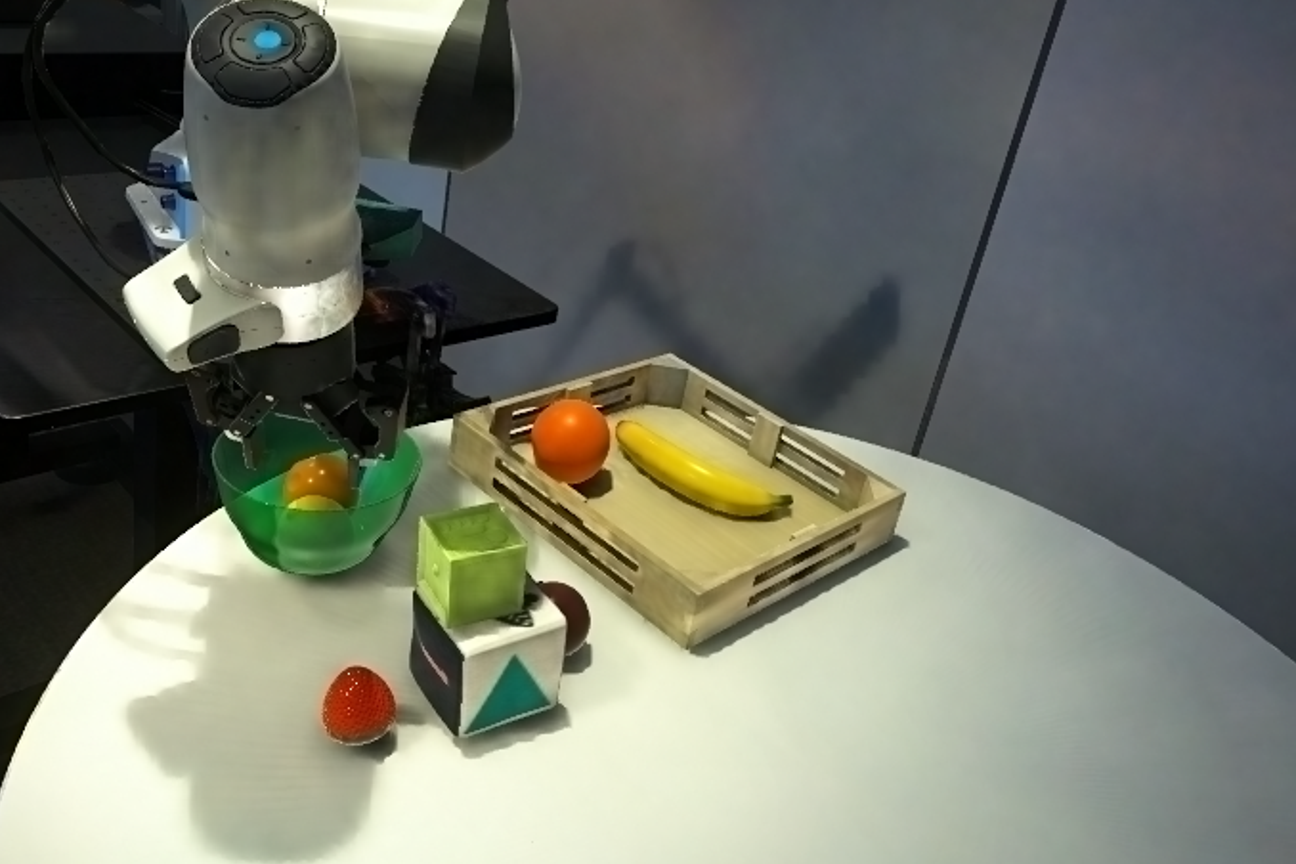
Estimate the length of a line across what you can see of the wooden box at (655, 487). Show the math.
Actual span ~ 32.1 cm
Opposite edges: (504, 399), (814, 580)
Span in the image = sqrt((814 - 504)**2 + (580 - 399)**2) = 359 px
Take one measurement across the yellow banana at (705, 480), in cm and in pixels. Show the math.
Actual span ~ 16.0 cm
Opposite edges: (617, 439), (768, 510)
Span in the image = sqrt((768 - 617)**2 + (510 - 439)**2) = 167 px
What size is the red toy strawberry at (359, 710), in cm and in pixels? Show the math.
Actual span ~ 4.6 cm
Opposite edges: (332, 684), (384, 735)
Span in the image = sqrt((384 - 332)**2 + (735 - 684)**2) = 73 px
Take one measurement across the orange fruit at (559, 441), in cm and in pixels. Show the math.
Actual span ~ 6.8 cm
Opposite edges: (531, 441), (609, 441)
Span in the image = 609 - 531 = 78 px
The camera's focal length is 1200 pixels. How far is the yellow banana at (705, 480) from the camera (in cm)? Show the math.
Depth = focal length * actual span / span in the image = 1200 * 16.0 / 167 = 115.0 cm
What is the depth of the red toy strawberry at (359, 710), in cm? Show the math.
Depth = focal length * actual span / span in the image = 1200 * 4.6 / 73 = 75.6 cm
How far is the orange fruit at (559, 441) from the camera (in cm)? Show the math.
Depth = focal length * actual span / span in the image = 1200 * 6.8 / 78 = 104.6 cm
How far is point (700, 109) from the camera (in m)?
2.04
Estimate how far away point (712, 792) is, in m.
0.78
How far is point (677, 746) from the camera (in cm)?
81.0
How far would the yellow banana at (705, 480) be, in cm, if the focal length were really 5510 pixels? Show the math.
Depth = focal length * actual span / span in the image = 5510 * 16.0 / 167 = 527.9 cm
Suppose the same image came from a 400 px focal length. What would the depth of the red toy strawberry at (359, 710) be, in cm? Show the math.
Depth = focal length * actual span / span in the image = 400 * 4.6 / 73 = 25.2 cm
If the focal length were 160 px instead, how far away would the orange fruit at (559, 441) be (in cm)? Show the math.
Depth = focal length * actual span / span in the image = 160 * 6.8 / 78 = 13.9 cm
